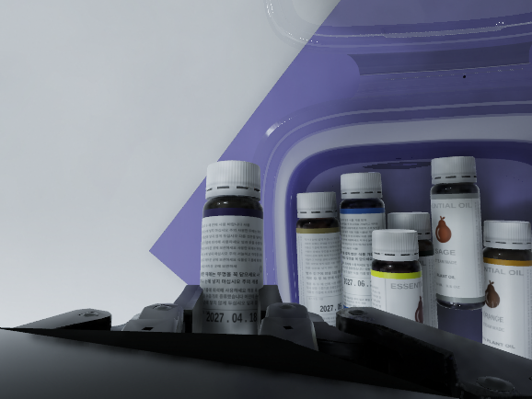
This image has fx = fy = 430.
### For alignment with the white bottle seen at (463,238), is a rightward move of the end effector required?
yes

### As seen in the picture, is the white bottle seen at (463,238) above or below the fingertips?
above

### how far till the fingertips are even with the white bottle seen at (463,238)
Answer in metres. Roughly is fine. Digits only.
0.05

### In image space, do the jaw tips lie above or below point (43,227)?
below

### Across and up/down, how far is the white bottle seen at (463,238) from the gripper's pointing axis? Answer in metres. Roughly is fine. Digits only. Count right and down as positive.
(0.11, -0.02)

